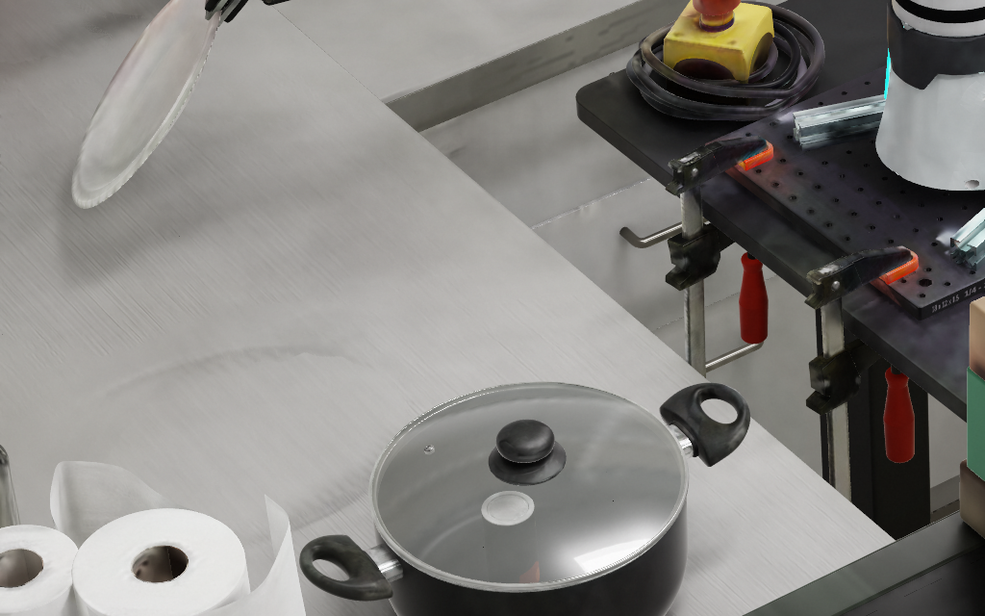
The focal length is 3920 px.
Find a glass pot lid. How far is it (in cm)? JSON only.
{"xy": [602, 500], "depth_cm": 295.7}
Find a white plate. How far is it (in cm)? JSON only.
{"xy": [170, 79], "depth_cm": 346.8}
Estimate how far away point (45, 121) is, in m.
3.650
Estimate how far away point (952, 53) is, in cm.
317.1
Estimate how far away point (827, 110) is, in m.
3.347
